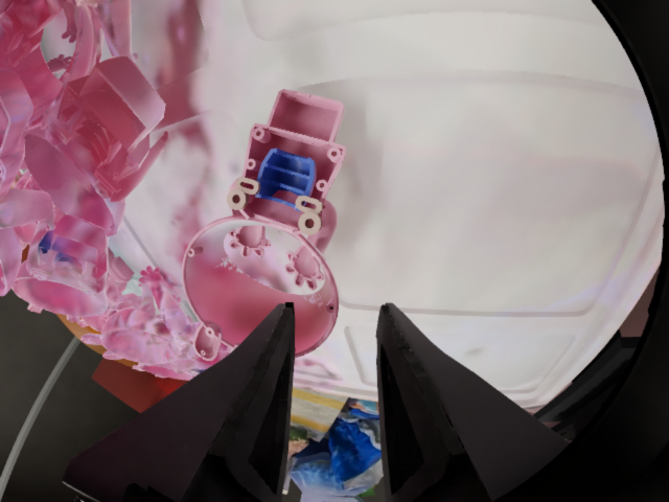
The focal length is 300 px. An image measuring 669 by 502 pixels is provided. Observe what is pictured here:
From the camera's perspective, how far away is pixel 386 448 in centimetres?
7.3

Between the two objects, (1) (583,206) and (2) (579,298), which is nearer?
(1) (583,206)

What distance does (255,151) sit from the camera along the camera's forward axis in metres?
0.096

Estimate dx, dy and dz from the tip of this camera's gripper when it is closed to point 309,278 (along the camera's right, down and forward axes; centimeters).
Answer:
(-1.1, -1.1, 3.0)

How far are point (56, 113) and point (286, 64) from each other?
0.076m

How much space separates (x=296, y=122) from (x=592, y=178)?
0.112 meters

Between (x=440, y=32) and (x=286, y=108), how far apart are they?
57 mm

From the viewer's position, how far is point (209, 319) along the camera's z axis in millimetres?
108

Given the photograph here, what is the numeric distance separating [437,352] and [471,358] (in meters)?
0.144

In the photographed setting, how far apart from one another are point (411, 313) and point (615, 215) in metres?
0.114

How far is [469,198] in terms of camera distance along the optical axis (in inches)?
4.11

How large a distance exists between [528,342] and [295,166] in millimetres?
168

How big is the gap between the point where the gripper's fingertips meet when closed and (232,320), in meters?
0.045

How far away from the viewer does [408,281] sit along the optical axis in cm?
14.5

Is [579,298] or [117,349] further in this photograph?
[117,349]

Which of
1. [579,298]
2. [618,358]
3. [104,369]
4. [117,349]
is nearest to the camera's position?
[579,298]

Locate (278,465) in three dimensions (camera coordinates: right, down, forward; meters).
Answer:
(-0.016, 0.061, 0.069)

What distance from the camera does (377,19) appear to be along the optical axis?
0.224ft

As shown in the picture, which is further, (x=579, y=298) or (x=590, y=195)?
(x=579, y=298)

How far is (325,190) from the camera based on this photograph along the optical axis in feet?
0.298

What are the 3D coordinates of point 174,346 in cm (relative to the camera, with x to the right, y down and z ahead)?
(-10.6, 6.3, 17.1)

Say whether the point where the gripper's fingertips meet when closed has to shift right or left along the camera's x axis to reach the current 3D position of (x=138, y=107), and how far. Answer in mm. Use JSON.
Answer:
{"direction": "left", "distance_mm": 45}

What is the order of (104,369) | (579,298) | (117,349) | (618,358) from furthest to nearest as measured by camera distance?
(104,369)
(618,358)
(117,349)
(579,298)

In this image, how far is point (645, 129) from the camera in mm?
58

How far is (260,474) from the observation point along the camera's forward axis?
6.7 centimetres

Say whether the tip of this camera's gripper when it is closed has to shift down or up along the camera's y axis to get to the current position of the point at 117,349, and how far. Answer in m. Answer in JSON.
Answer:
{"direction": "down", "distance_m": 0.041}

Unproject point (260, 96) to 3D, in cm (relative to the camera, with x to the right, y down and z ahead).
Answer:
(-2.6, -5.5, 9.5)
